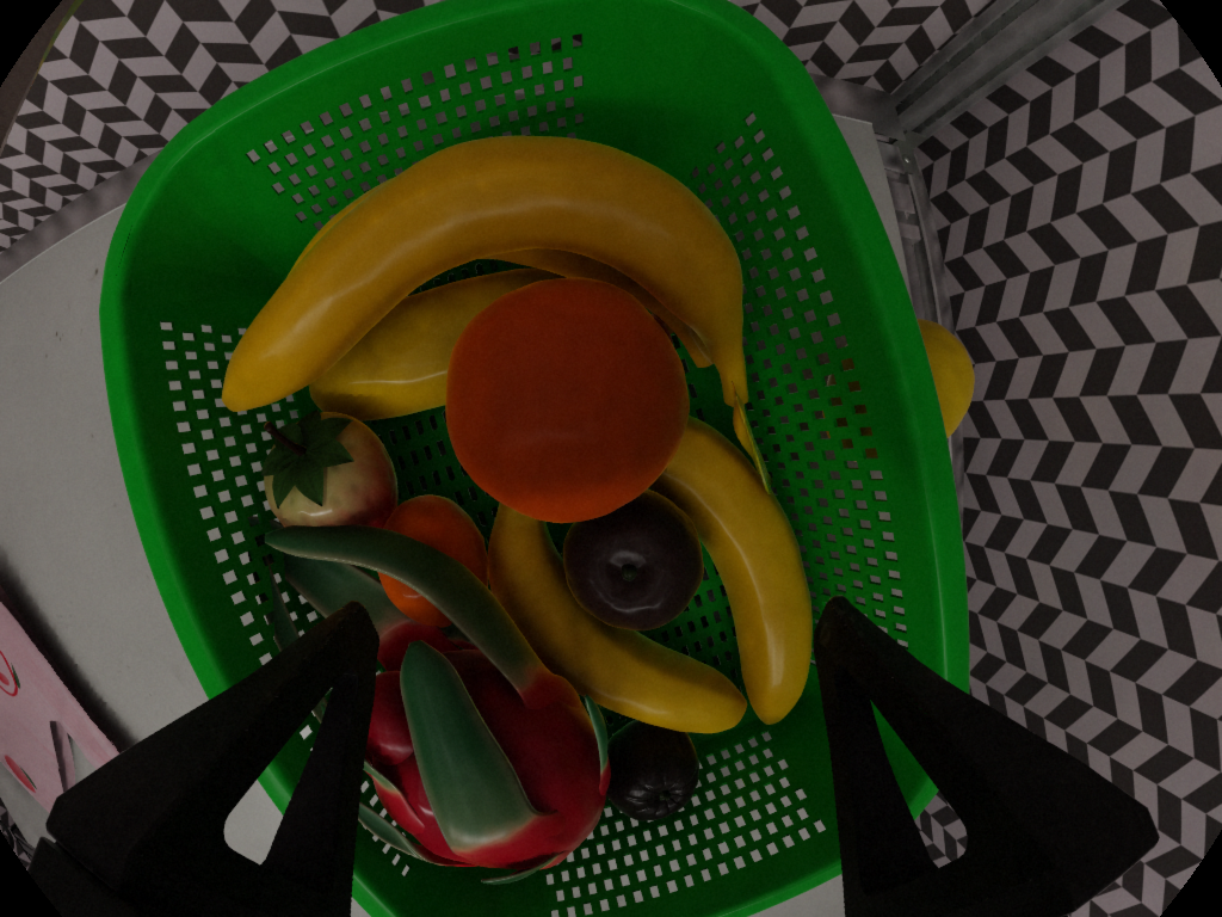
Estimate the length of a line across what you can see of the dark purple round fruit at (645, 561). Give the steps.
True size ≈ 4.9 cm
Edges: (572, 594), (698, 538)
Size in pixels = √((698 - 572)² + (594 - 538)²) = 138 px
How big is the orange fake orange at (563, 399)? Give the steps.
True size ≈ 6.6 cm
Edges: (458, 460), (669, 339)
Size in pixels = √((669 - 458)² + (460 - 339)²) = 243 px
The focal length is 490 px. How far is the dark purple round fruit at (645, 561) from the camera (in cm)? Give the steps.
Depth = focal length × true size / size in pixels = 490 × 4.9 / 138 = 17.4 cm
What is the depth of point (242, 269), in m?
0.162
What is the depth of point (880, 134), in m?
0.243
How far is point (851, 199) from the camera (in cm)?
12.5
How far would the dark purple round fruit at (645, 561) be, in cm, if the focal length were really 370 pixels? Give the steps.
Depth = focal length × true size / size in pixels = 370 × 4.9 / 138 = 13.1 cm
